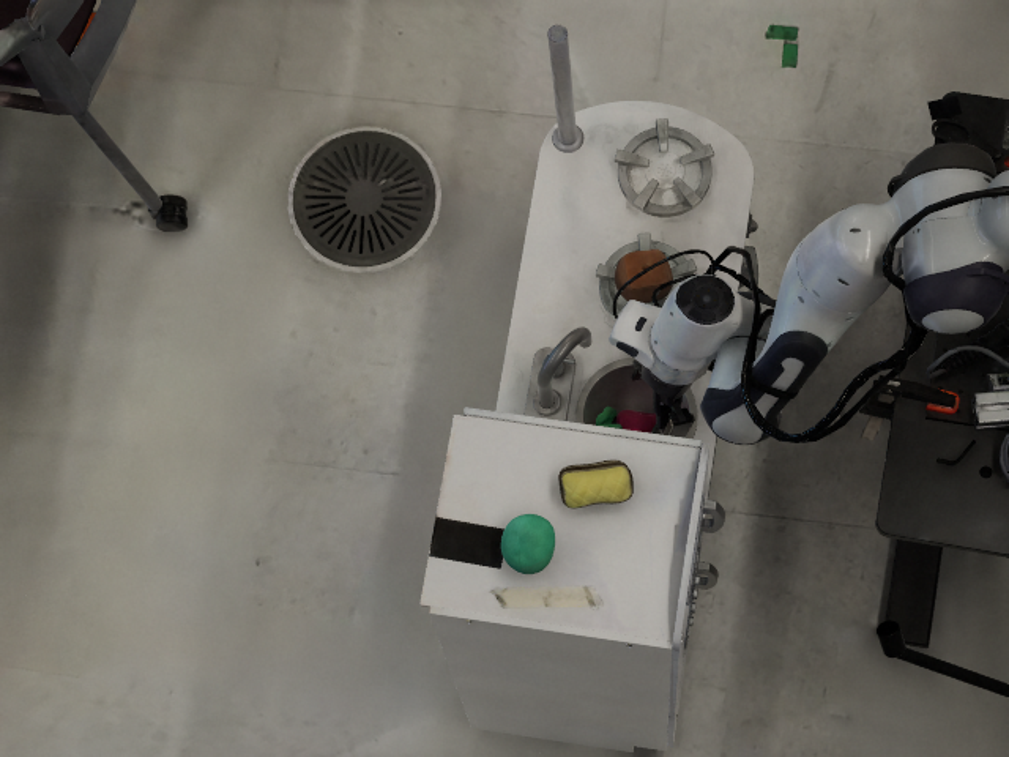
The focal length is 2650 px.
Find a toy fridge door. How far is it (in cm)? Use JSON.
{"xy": [689, 559], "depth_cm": 309.5}
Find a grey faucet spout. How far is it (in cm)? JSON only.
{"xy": [543, 377], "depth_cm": 347.0}
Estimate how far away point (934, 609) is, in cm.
392.9
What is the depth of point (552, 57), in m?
3.424
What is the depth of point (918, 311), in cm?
294.1
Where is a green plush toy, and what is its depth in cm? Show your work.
Pixel: (533, 548)
Endpoints: (528, 514), (528, 573)
Apparent size = 573 − 514 = 59 px
Physical size ≈ 7.0 cm
Distance from the camera = focal length × physical size ÷ apparent size = 2650 × 7.0 ÷ 59 = 314.4 cm
